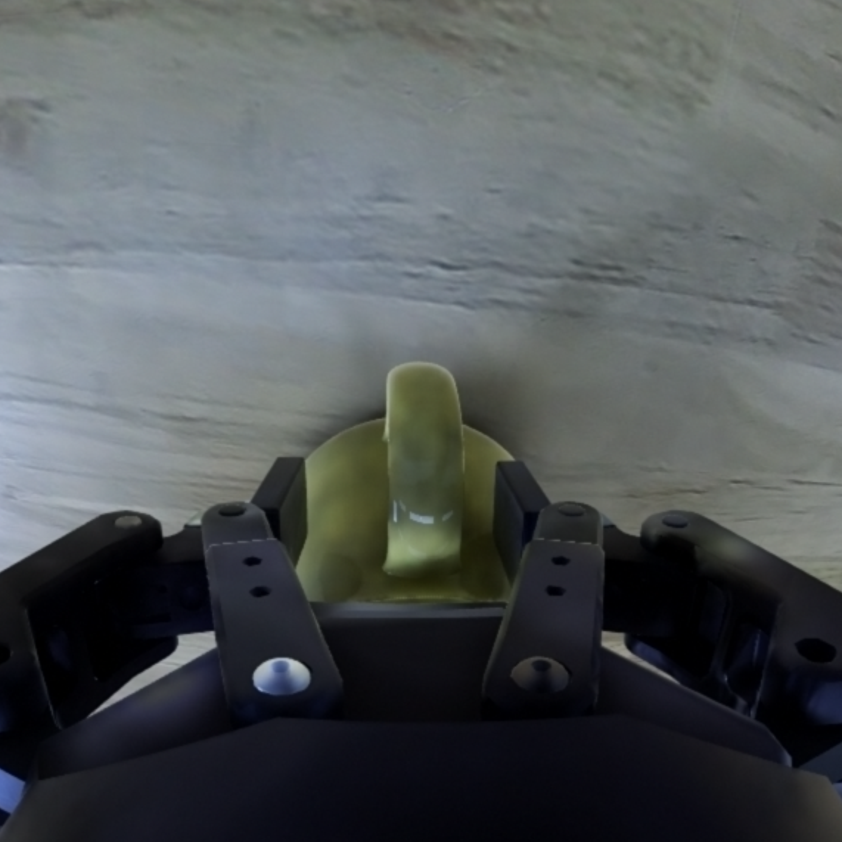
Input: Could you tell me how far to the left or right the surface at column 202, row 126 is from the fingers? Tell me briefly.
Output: It's 5.2 cm left.
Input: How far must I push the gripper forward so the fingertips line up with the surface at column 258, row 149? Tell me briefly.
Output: 1.9 cm ahead.
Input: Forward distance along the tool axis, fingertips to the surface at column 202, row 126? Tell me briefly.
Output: I'd say 1.7 cm.
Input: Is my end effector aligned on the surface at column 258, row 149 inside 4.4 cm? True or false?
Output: False
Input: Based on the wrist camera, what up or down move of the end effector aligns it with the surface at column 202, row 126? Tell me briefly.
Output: 9.5 cm up in the wrist view.
